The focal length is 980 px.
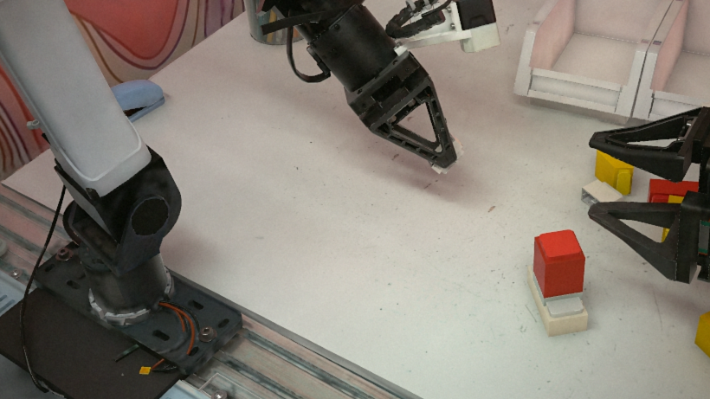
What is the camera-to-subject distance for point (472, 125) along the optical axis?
39.65 inches

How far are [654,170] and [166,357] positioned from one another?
1.323ft

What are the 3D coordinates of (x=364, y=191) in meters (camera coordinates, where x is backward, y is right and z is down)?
(-0.945, 0.010, -0.007)

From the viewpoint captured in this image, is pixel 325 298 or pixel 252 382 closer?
pixel 252 382

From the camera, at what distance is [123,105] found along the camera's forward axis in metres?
1.05

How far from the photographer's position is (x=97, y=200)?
2.408 ft

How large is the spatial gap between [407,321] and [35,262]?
1.178 ft

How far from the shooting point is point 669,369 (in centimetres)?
75.3

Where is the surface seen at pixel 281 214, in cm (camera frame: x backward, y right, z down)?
(-93.1, -6.9, 1.4)

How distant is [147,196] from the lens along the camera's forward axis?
757mm

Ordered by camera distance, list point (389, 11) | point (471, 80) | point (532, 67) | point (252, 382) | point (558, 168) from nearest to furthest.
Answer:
point (252, 382), point (558, 168), point (532, 67), point (471, 80), point (389, 11)

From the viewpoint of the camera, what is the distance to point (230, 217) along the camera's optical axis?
934 millimetres

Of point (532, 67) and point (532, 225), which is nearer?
point (532, 225)

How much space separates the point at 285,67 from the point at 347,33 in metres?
0.33

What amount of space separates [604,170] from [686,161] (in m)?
0.27

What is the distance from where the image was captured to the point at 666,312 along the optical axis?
0.80 metres

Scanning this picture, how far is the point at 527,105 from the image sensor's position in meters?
1.02
